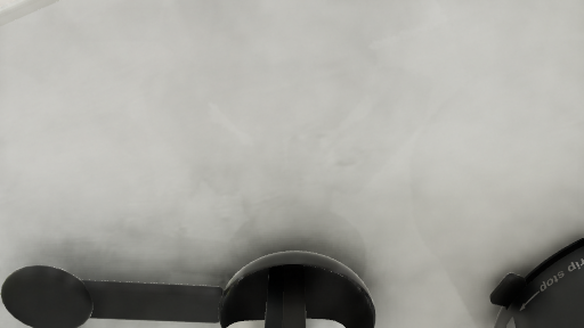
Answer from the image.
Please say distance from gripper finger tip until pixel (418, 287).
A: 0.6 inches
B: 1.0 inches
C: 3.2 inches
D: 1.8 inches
D
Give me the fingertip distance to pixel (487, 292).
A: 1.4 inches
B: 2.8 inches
B
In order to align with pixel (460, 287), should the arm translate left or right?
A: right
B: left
A
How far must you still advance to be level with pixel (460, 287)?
0.2 inches
